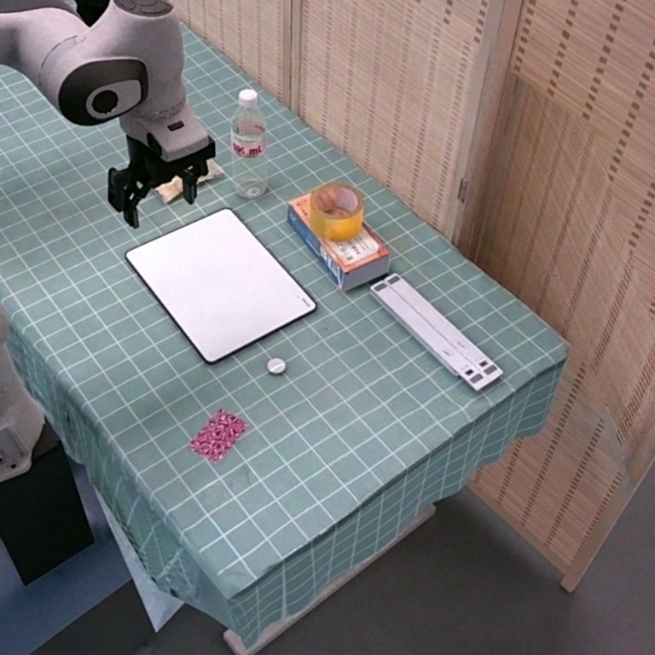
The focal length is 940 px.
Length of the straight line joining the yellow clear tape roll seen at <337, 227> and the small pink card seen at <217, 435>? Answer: 0.43 meters
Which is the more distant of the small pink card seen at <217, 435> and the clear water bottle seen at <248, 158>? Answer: the clear water bottle
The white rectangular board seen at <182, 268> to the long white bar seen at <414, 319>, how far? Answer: 0.42 meters
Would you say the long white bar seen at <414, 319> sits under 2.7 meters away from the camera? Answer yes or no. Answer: yes
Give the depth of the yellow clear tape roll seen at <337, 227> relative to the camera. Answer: 1.64 meters
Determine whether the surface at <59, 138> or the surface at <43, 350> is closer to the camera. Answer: the surface at <43, 350>
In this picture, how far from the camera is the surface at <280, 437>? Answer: 1.47 meters
